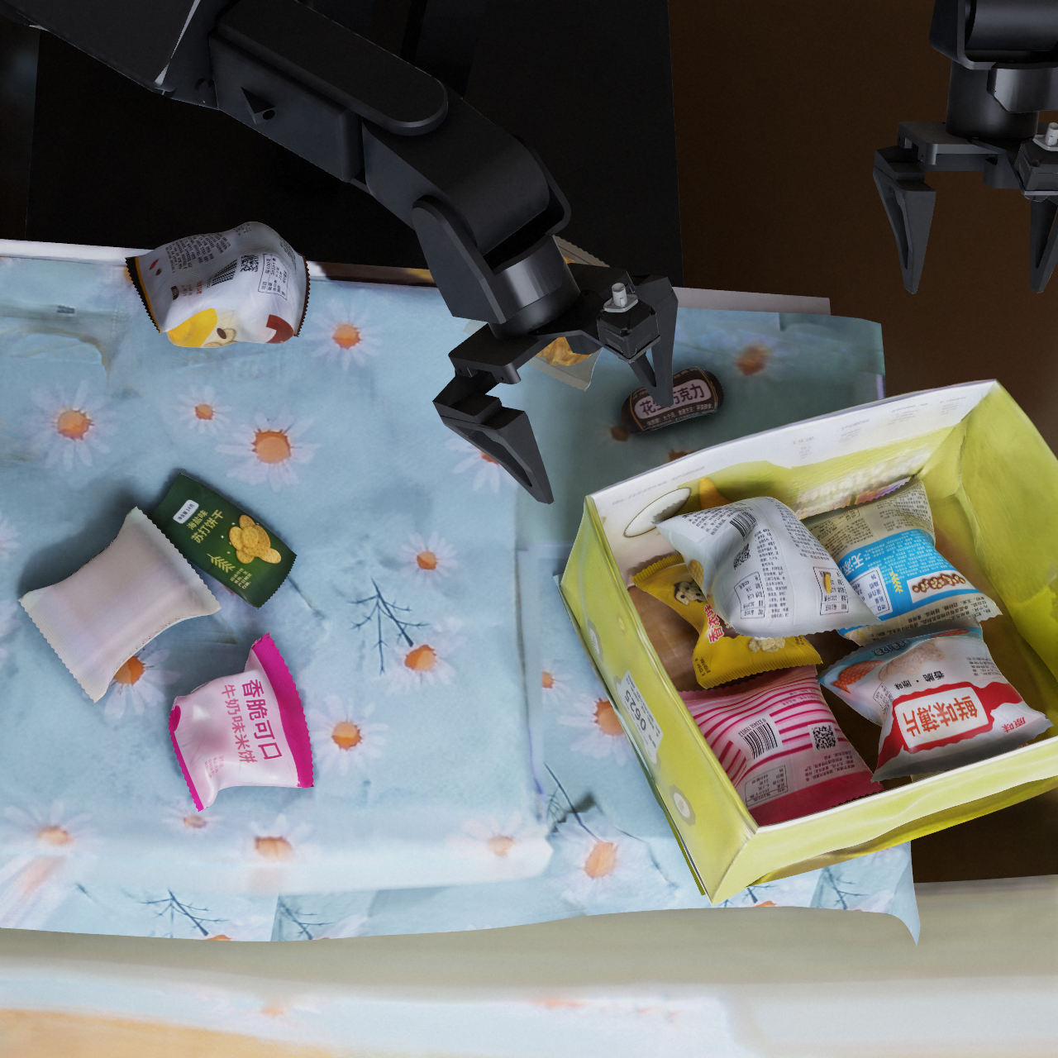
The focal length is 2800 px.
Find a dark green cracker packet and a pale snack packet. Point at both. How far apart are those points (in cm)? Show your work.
Dark green cracker packet: pixel (249, 557), depth: about 185.2 cm
Pale snack packet: pixel (131, 585), depth: about 179.3 cm
Difference across the image: about 7.1 cm
Depth difference = 185.2 - 179.3 = 5.9 cm
Straight-line distance = sqrt(difference across the image^2 + depth difference^2) = sqrt(7.1^2 + 5.9^2) = 9.2 cm
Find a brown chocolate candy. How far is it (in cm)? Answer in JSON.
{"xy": [699, 395], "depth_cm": 196.3}
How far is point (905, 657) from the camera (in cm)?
178.3
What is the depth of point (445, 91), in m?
1.61
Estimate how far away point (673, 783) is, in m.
1.78
